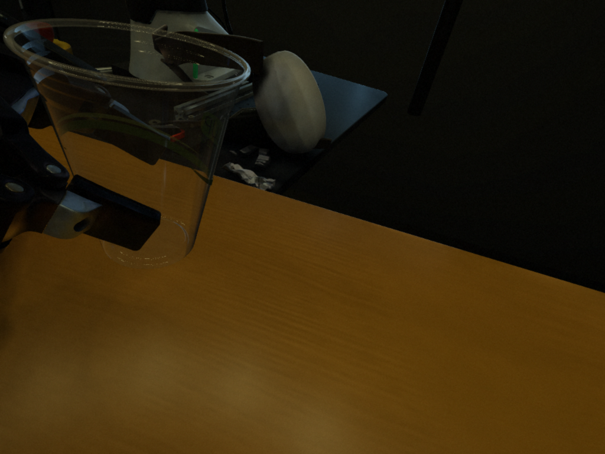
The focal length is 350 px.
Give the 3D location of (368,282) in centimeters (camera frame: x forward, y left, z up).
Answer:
(29.8, -5.6, -4.8)

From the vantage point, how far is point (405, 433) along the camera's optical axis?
0.675ft

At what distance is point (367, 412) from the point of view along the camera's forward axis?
212mm

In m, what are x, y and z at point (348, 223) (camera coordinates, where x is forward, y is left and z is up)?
(0.360, -0.047, 0.003)

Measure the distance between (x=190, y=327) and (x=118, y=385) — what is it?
0.174 feet

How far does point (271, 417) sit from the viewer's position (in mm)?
202

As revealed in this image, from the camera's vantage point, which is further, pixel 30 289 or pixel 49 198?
pixel 30 289

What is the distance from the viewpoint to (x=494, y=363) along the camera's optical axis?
0.25 metres

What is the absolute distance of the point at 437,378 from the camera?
0.24 m

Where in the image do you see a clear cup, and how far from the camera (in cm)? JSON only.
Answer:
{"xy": [98, 88], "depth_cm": 12.0}

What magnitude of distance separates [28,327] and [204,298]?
0.11 meters

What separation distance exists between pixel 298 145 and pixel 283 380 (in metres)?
0.35

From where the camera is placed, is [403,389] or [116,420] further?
[403,389]

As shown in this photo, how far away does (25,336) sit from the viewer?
21.7cm

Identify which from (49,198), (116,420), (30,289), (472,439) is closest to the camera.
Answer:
(49,198)

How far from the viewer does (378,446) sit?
198mm

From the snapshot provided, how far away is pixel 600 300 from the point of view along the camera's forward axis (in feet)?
1.07
